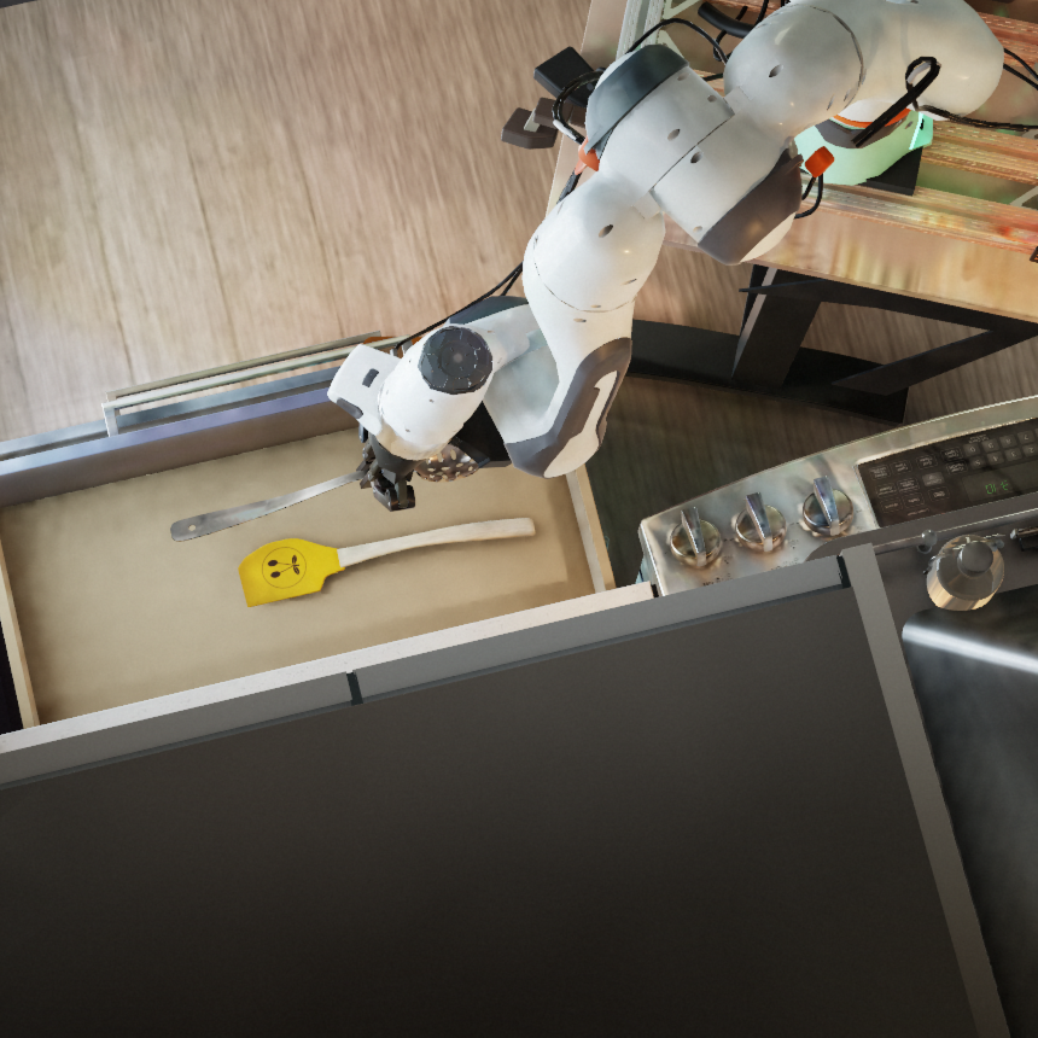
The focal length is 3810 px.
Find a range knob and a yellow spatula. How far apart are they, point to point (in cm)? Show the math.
Range knob: at (826, 512), depth ≈ 386.0 cm
Yellow spatula: at (263, 566), depth ≈ 406.7 cm
Gap across the image ≈ 58.2 cm
Depth gap = 406.7 - 386.0 = 20.7 cm
Total distance = √(gap across the image² + depth gap²) = √(58.2² + 20.7²) = 61.8 cm
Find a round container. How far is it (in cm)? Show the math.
Pixel: (971, 573)
Edge pixels: (964, 534), (964, 610)
Span in the image = 610 - 534 = 76 px
True span ≈ 6.2 cm
Distance = focal length × true span / span in the image = 3810 × 6.2 / 76 = 310.8 cm
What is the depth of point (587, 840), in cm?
223.6
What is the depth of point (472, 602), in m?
4.062
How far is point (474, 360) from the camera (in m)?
3.659
